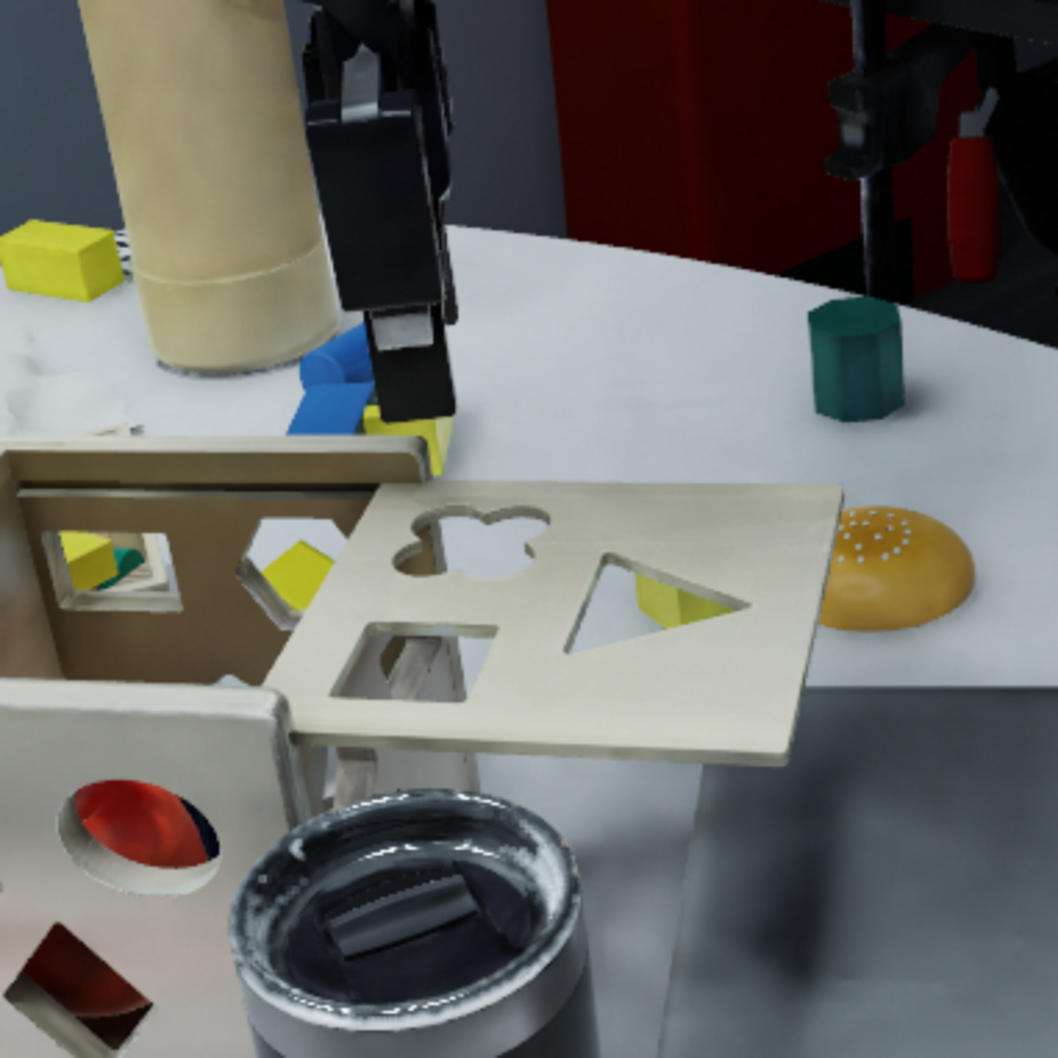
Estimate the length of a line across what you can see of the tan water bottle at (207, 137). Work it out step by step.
Real span: about 8.9 cm
Edges: (111, 156), (302, 119)
Apparent span = sqrt((302 - 111)^2 + (156 - 119)^2) = 195 px
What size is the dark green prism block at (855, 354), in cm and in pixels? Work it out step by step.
Real span: about 5.3 cm
Edges: (853, 297), (859, 421)
Apparent span = sqrt((859 - 853)^2 + (421 - 297)^2) = 124 px
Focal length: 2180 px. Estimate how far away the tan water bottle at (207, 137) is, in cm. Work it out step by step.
Distance = focal length * real span / apparent span = 2180 * 8.9 / 195 = 99.5 cm
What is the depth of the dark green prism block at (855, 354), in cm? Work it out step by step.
Distance = focal length * real span / apparent span = 2180 * 5.3 / 124 = 93.2 cm
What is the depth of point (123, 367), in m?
1.048
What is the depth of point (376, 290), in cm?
55.5
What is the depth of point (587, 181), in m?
2.563
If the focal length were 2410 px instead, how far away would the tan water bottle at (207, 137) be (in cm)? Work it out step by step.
Distance = focal length * real span / apparent span = 2410 * 8.9 / 195 = 110.0 cm
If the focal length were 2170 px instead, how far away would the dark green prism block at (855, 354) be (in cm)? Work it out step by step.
Distance = focal length * real span / apparent span = 2170 * 5.3 / 124 = 92.8 cm
